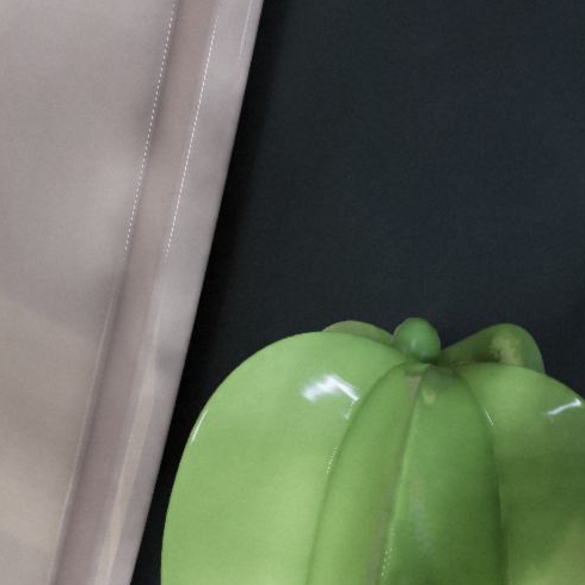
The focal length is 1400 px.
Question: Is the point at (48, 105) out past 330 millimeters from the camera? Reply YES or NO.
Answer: NO.

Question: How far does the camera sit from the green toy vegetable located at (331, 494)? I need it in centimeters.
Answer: 13.0

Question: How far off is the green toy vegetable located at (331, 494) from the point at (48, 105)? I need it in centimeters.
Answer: 10.0

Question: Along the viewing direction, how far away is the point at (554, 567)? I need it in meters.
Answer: 0.130

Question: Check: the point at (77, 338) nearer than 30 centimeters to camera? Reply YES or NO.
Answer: YES.

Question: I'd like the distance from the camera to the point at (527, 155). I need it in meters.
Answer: 0.216

